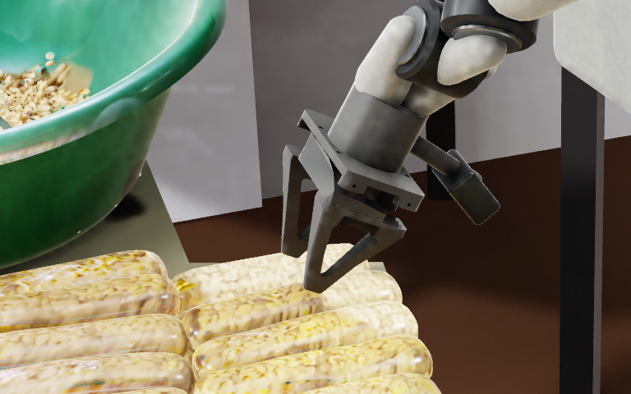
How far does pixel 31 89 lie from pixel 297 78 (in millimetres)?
1128

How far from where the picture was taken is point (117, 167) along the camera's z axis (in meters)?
1.843

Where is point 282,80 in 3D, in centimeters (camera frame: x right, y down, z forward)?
(-4.6, -16.0, 318.6)

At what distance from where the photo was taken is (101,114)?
1.724 m

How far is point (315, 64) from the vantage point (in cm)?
318.8

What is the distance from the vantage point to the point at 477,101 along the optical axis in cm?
328.4

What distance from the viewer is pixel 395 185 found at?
5.228ft

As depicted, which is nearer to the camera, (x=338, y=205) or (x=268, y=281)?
(x=338, y=205)

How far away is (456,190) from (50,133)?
302 mm

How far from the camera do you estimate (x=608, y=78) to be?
177.0 cm

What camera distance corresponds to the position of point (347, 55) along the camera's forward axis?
125.76 inches

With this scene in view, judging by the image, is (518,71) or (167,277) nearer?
(167,277)

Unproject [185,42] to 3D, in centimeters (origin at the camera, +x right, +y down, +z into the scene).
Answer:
(-10.1, -12.0, 180.2)

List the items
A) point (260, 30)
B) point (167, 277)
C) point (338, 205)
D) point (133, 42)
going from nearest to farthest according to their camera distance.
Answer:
point (338, 205)
point (167, 277)
point (133, 42)
point (260, 30)

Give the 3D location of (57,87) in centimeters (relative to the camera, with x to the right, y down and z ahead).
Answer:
(-23.1, -9.8, 208.8)

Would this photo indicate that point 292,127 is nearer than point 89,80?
No

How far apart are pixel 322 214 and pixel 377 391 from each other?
12.7 centimetres

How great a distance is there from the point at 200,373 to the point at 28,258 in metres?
0.285

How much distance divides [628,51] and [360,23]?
146.0 centimetres

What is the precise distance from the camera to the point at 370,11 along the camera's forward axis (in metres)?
3.171

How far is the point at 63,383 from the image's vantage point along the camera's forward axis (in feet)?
5.191

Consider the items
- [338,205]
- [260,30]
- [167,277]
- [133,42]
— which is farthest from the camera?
[260,30]
